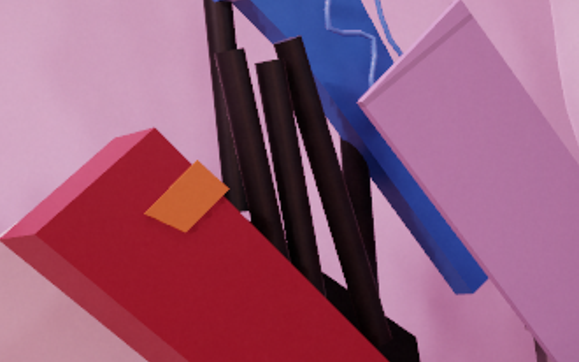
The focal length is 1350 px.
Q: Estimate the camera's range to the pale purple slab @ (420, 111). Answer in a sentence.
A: The pale purple slab @ (420, 111) sits 0.259 m from the camera.
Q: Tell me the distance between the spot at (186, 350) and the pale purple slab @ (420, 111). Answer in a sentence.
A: Taking depth into account, the spot at (186, 350) and the pale purple slab @ (420, 111) are 0.064 m apart.
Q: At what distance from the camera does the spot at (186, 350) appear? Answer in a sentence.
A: Relative to the camera, the spot at (186, 350) sits at a depth of 0.243 m.
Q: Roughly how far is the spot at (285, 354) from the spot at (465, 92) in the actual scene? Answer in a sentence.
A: The Euclidean distance from the spot at (285, 354) to the spot at (465, 92) measures 0.063 m.
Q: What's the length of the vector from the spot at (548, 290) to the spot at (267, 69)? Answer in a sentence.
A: distance from the spot at (548, 290) to the spot at (267, 69) is roughly 0.075 m
